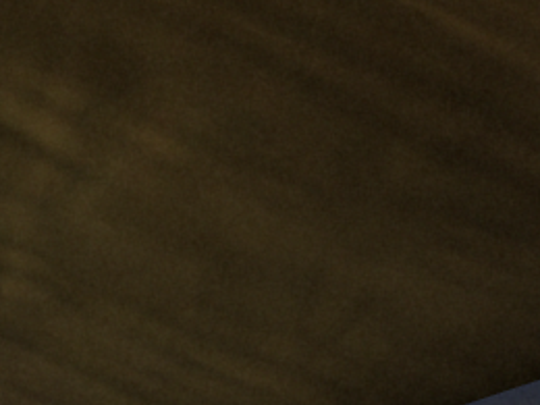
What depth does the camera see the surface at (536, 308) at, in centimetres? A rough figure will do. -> It's about 24 cm away.
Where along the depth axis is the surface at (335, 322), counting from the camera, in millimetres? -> Approximately 251 mm.
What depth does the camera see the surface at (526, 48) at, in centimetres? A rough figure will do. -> That's 22 cm.
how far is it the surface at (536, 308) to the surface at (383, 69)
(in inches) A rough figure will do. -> ~3 in
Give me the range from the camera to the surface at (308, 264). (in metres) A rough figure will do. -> 0.25 m.
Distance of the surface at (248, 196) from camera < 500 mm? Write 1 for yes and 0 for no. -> 1
